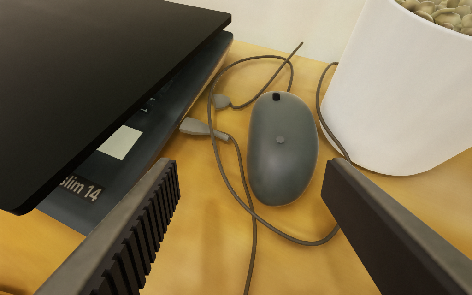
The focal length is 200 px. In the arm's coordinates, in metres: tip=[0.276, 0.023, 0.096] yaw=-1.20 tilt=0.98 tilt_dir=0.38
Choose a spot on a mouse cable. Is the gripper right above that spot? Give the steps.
Mouse cable: at (317, 242)
Going straight down, the gripper lands at: (246, 203)
Offset right in the picture ≈ 0.046 m
Offset up in the picture ≈ -0.028 m
Picture right, in the arm's axes = (cos(yaw), sin(yaw)) = (cos(-1.20), sin(-1.20)) = (0.362, -0.932)
Picture up, in the arm's axes = (-sin(yaw), cos(yaw)) = (0.932, 0.362)
Move = offset right * picture right + offset up * picture up = 0.046 * (0.362, -0.932) + (-0.028) * (0.932, 0.362) = (-0.009, -0.053) m
New position = tip + move = (0.276, 0.023) + (-0.009, -0.053) = (0.267, -0.030) m
Distance to move = sqrt((-0.009)^2 + (-0.053)^2) = 0.054 m
Lined up (within 0.02 m)? 0.054 >= 0.02, so no
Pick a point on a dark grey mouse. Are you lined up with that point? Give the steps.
Dark grey mouse: at (287, 155)
Going straight down, the gripper lands at: (246, 203)
Offset right in the picture ≈ 0.029 m
Offset up in the picture ≈ 0.025 m
Picture right, in the arm's axes = (cos(yaw), sin(yaw)) = (cos(-1.20), sin(-1.20)) = (0.362, -0.932)
Picture up, in the arm's axes = (-sin(yaw), cos(yaw)) = (0.932, 0.362)
Move = offset right * picture right + offset up * picture up = 0.029 * (0.362, -0.932) + 0.025 * (0.932, 0.362) = (0.034, -0.018) m
New position = tip + move = (0.276, 0.023) + (0.034, -0.018) = (0.310, 0.005) m
Distance to move = sqrt(0.034^2 + (-0.018)^2) = 0.038 m
Lined up (within 0.02 m)? 0.038 >= 0.02, so no
